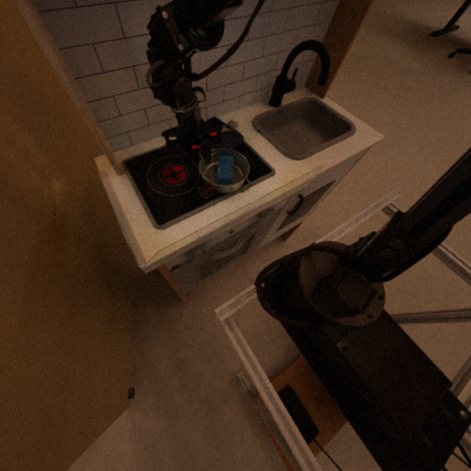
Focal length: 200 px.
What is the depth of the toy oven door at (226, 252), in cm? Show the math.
Real size ≈ 32.9 cm
Edge pixels: (177, 282), (272, 226)
Size in pixels = √((272 − 177)² + (282 − 226)²) = 110 px
Depth = focal length × real size / size in pixels = 200 × 32.9 / 110 = 59.8 cm
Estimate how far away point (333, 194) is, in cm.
127.4
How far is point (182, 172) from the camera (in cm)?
41.0
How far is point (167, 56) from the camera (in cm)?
18.3
